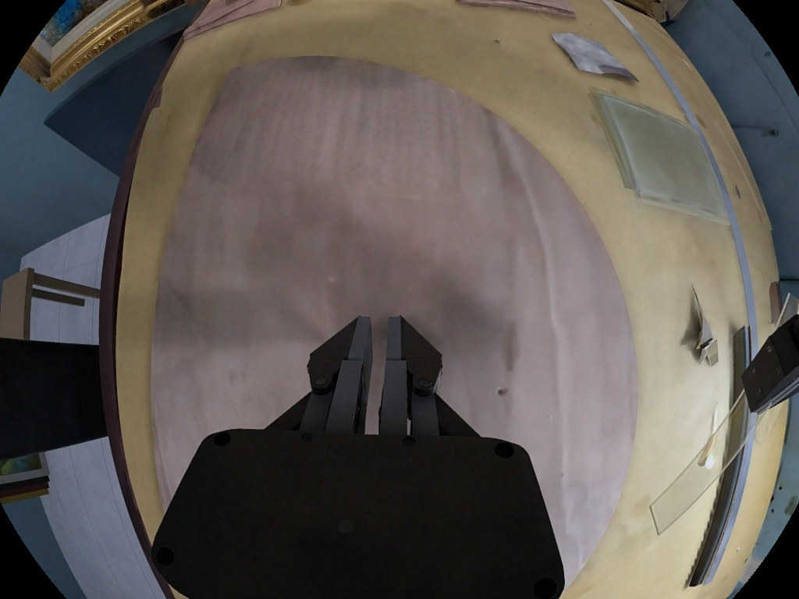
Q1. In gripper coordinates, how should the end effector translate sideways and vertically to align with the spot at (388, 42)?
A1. left 1 millimetre, then up 223 millimetres

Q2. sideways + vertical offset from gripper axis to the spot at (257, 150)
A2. left 104 millimetres, then up 108 millimetres

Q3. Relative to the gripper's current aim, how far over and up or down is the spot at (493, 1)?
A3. right 126 millimetres, then up 320 millimetres

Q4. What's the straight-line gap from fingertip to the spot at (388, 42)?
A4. 288 millimetres

